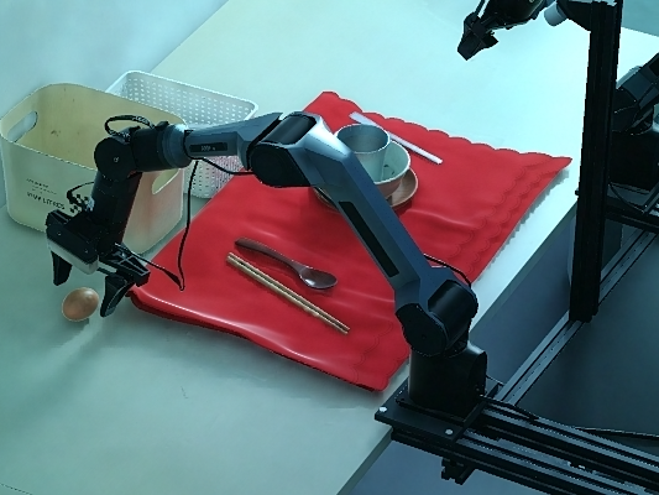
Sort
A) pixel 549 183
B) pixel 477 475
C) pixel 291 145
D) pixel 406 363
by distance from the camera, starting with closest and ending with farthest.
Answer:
pixel 291 145 < pixel 406 363 < pixel 549 183 < pixel 477 475

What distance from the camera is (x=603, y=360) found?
414.5 centimetres

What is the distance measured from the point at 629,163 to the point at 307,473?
76.3 centimetres

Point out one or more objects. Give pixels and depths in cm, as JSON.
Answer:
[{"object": "brown egg", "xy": [77, 311], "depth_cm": 415.5}, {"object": "brown wooden spoon", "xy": [324, 279], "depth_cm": 426.0}]

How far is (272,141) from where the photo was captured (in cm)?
387.8

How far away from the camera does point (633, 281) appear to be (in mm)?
4298

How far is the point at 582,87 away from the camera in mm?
4702

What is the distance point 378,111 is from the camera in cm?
463.4

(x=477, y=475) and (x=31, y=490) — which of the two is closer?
(x=31, y=490)

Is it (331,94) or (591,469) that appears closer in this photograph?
(591,469)

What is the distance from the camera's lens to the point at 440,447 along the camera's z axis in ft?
13.05

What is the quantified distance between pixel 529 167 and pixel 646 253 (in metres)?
0.24

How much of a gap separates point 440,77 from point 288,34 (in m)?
0.26

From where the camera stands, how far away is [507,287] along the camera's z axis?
14.018ft

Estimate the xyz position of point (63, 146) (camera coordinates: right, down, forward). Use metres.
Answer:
(-0.377, -0.143, 4.458)

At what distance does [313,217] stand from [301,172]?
1.706 feet

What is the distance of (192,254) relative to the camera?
14.060 ft

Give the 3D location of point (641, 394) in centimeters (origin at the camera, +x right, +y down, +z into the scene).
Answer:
(40.5, 19.1, 408.6)
